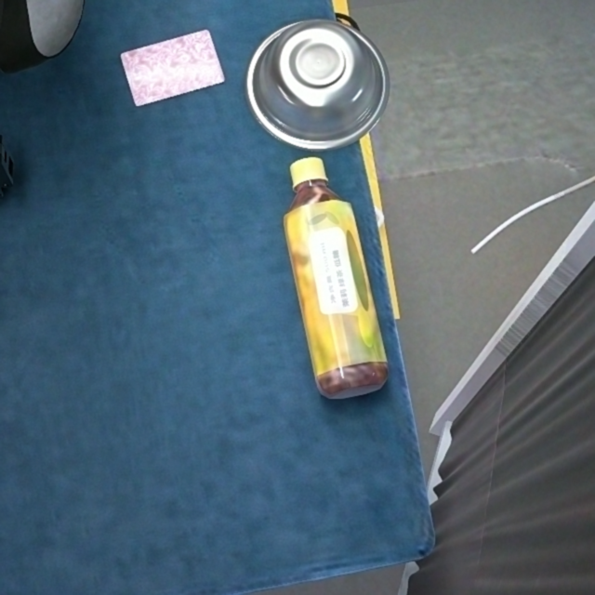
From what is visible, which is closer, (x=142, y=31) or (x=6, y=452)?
(x=6, y=452)

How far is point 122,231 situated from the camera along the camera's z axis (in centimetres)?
101.6

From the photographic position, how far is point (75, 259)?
100.9 centimetres

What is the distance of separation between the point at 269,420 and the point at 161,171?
0.821ft

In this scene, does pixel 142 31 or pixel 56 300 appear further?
pixel 142 31

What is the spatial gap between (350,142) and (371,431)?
0.268 m

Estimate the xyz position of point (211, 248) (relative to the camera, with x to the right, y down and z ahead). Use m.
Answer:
(-0.077, -0.044, 1.013)

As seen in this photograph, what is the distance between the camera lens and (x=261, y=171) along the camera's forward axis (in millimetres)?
1033

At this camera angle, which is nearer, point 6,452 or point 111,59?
point 6,452

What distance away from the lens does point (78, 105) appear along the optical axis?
3.441 feet

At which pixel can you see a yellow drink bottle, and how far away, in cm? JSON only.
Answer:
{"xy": [332, 290], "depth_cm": 94.0}

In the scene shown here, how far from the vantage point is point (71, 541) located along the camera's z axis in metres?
0.942

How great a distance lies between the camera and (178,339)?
99.0 cm

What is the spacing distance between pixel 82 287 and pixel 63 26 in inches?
11.72

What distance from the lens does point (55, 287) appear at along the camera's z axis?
39.42 inches

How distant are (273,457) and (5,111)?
40.7cm

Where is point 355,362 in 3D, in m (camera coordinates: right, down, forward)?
(0.048, 0.053, 0.924)

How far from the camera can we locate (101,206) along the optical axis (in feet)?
3.354

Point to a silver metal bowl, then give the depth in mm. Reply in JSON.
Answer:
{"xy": [334, 102], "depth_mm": 1008}

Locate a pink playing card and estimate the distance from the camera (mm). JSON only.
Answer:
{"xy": [160, 70], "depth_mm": 1058}
